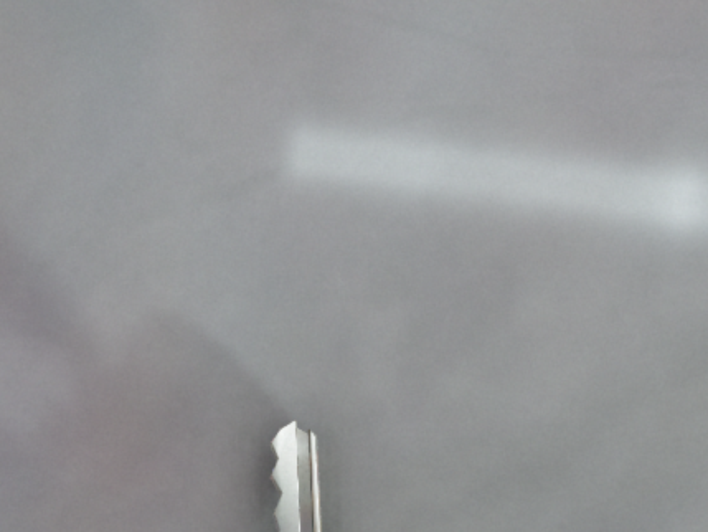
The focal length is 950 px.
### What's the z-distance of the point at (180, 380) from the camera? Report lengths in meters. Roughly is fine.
0.12

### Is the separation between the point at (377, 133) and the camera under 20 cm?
Yes.

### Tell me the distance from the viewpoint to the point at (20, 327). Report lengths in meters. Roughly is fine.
0.12

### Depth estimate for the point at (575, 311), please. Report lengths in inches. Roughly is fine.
5

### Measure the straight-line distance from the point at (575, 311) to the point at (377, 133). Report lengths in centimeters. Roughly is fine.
4

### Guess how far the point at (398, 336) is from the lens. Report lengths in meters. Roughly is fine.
0.12

